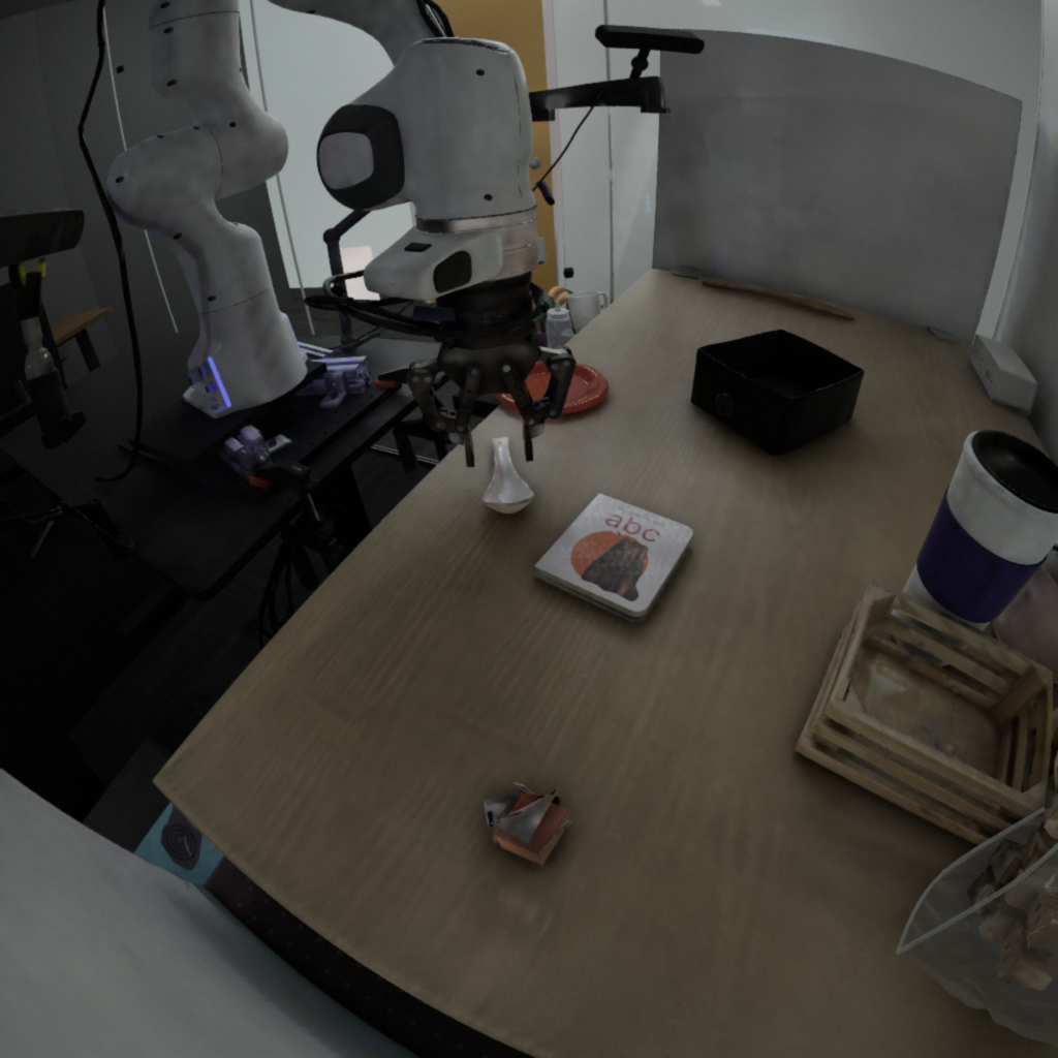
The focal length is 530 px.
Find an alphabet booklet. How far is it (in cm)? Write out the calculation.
Location: (625, 548)
Endpoints: (566, 531), (670, 579)
Span in the image = √((670 - 566)² + (579 - 531)²) = 115 px
Actual span ≈ 9.1 cm
Distance = focal length · actual span / span in the image = 530 · 9.1 / 115 = 41.9 cm
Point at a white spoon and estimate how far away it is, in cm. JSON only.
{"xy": [514, 489], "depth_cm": 47.8}
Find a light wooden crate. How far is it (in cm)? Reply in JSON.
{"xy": [884, 699], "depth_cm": 29.1}
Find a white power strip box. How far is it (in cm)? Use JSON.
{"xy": [1004, 366], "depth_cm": 57.3}
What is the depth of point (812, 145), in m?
0.723
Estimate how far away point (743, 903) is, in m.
0.218
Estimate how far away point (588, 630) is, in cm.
36.4
